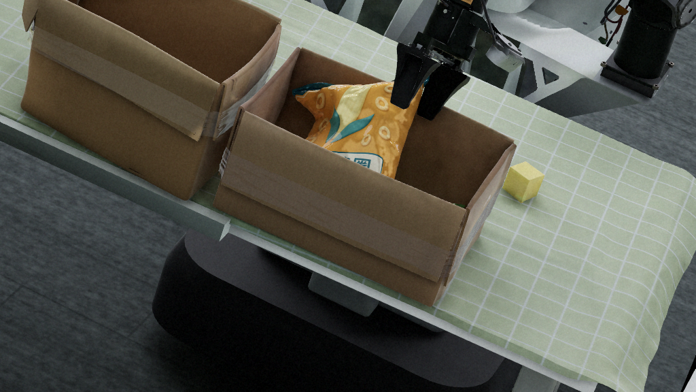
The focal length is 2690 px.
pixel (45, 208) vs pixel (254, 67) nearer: Pixel (254, 67).
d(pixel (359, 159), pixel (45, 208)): 1.4 metres.
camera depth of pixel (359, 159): 3.3 metres.
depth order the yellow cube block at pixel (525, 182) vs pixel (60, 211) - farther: Pixel (60, 211).
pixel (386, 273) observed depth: 3.3 metres.
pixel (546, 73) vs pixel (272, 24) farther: Pixel (546, 73).
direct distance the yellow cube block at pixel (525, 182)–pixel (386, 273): 0.3 metres.
